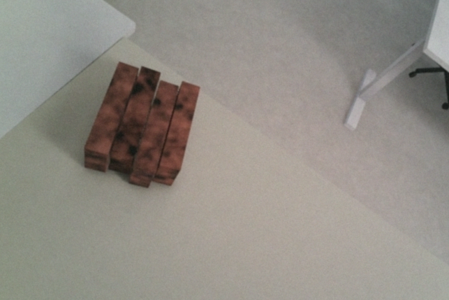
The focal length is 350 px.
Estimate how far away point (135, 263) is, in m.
0.729
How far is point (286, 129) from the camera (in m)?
2.037
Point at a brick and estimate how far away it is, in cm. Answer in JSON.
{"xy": [151, 158], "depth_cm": 73.0}
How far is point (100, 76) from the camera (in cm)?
87.8
